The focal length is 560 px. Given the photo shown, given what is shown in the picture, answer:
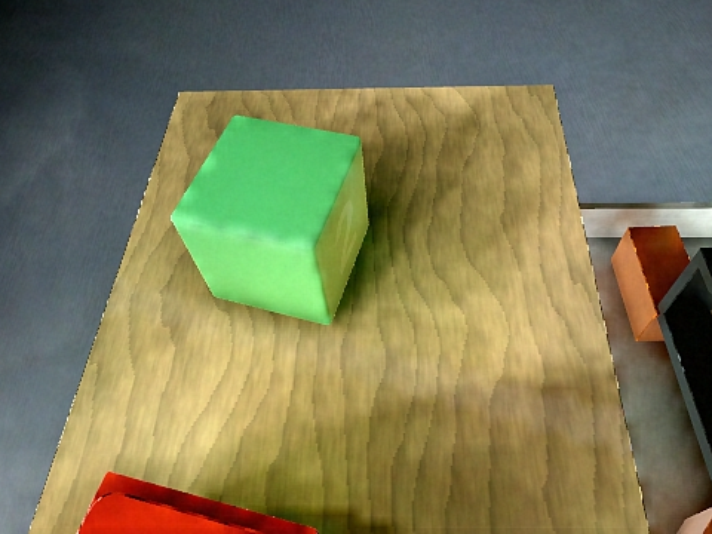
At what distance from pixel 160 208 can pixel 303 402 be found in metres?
0.067

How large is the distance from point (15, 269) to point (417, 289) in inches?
7.14

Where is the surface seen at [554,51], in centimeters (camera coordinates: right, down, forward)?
(10.0, -10.9, 28.1)

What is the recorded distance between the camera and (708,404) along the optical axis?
0.490 feet

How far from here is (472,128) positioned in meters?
0.155

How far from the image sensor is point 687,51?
0.274 meters

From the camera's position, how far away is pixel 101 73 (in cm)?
29.7

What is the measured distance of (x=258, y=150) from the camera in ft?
0.374

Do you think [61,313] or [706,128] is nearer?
[61,313]

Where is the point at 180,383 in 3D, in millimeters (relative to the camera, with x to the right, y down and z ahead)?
(-37, 24, 120)

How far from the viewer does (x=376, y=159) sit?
151mm

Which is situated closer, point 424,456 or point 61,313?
point 424,456

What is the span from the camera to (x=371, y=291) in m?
0.129

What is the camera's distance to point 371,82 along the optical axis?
0.912 feet

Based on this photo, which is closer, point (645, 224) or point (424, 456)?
point (424, 456)

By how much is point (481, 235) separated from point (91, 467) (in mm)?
97

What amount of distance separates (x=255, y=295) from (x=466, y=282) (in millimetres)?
47

